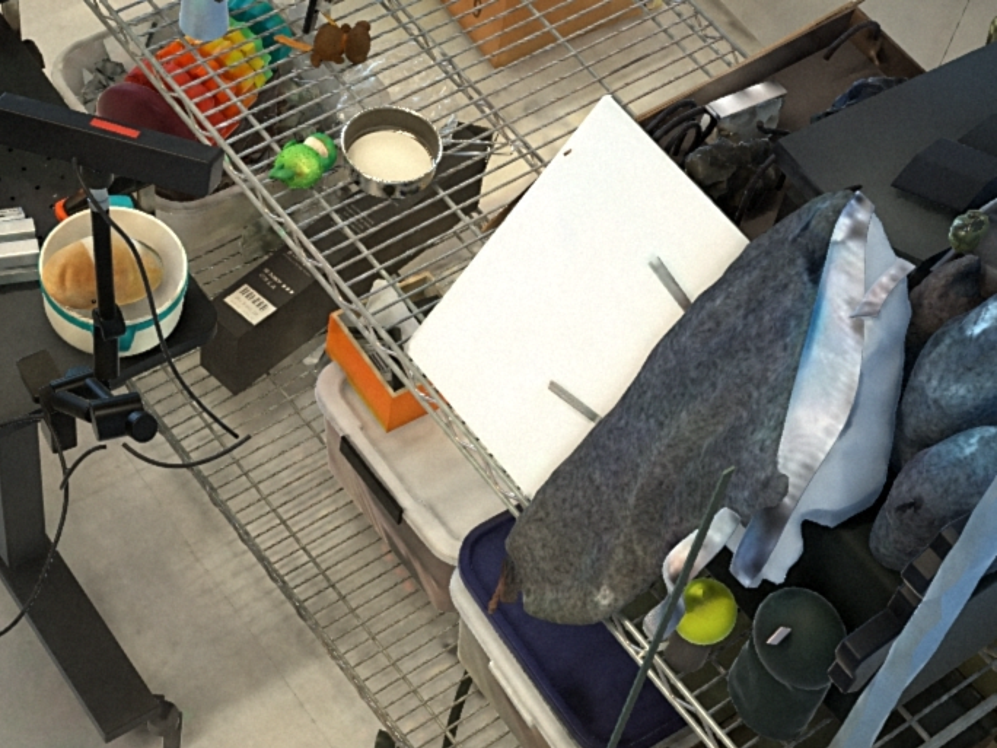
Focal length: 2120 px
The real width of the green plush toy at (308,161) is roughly 6 centimetres.
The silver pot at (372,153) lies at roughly 204 centimetres from the camera.
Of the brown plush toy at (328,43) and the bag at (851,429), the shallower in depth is the bag.
